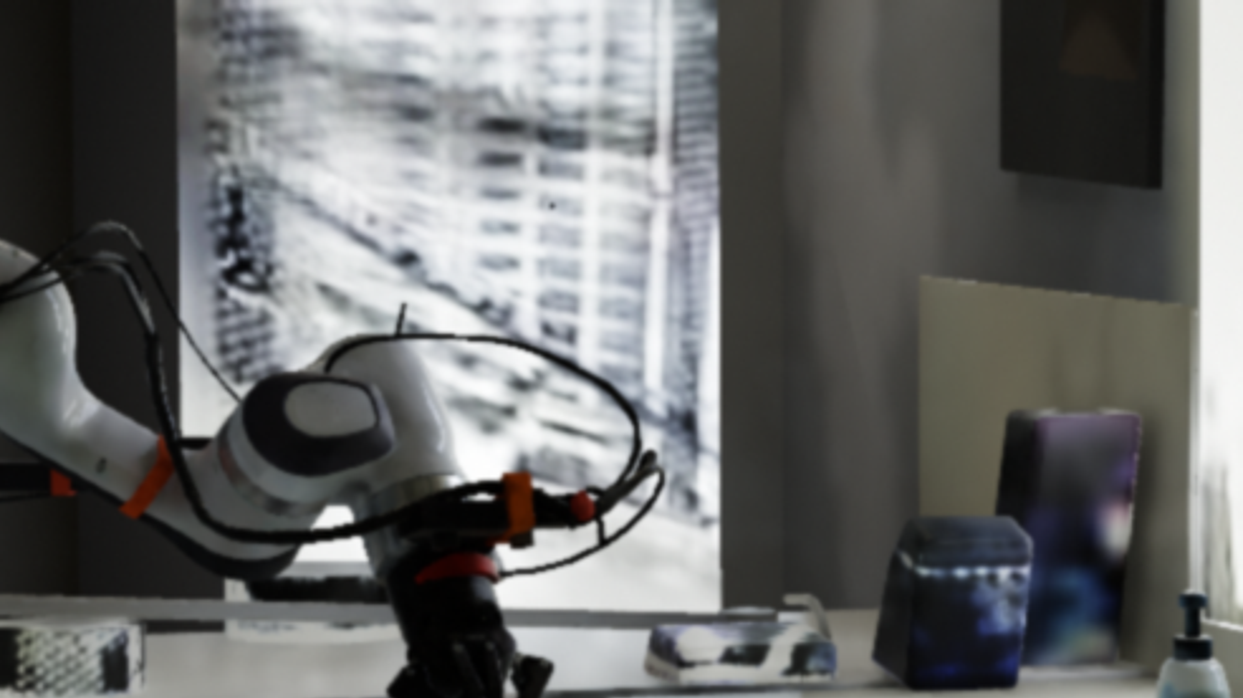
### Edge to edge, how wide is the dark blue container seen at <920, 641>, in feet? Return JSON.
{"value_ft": 0.4}

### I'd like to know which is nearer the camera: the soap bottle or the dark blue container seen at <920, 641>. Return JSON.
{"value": "soap bottle"}

